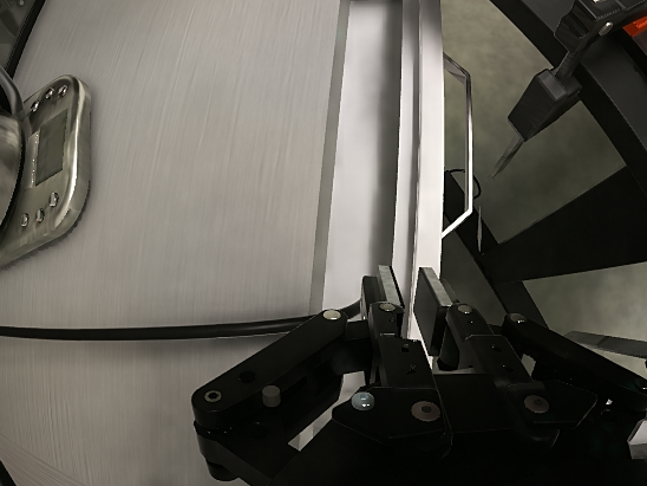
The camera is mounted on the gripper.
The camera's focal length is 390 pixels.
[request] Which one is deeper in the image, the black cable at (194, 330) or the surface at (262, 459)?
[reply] The black cable at (194, 330)
